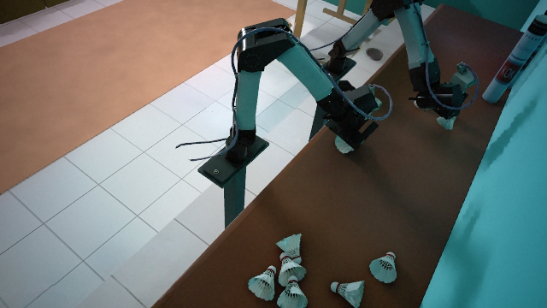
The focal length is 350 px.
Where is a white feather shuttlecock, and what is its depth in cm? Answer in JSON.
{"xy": [389, 258], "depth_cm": 87.8}
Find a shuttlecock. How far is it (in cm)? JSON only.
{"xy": [354, 295], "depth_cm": 79.8}
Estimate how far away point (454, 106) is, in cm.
102.2
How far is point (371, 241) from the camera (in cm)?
95.1
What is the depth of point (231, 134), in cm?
103.1
